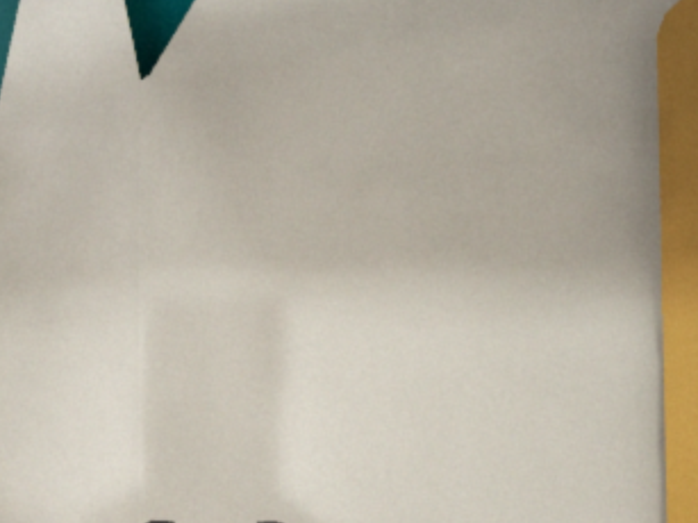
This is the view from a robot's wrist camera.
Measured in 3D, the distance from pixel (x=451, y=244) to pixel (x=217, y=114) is 5.5 cm.
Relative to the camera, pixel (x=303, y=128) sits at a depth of 18.7 cm.
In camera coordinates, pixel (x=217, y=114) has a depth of 19.6 cm.
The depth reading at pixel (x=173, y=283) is 19.8 cm.
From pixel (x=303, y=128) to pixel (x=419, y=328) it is 4.3 cm.
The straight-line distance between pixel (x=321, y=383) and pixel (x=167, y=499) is 4.2 cm.
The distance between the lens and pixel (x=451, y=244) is 17.3 cm.
